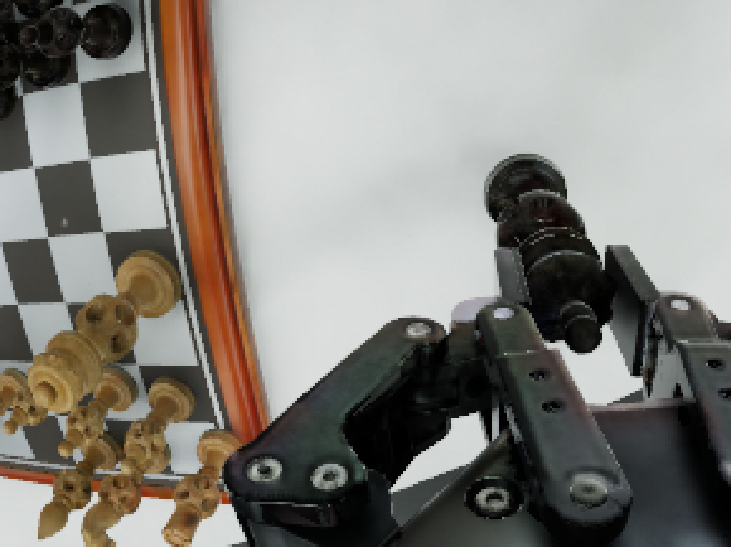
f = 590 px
delta to the tan pawn located at <167, 407> (gripper frame): 18.4 cm left / 11.1 cm down / 7.4 cm forward
the tan bishop located at <64, 482> alignment move from the tool axis: 25.0 cm left / 14.5 cm down
lateral move to align with the black pawn located at <61, 36>: 18.9 cm left
end effector tip to the tan knight located at <114, 490> distance: 25.8 cm
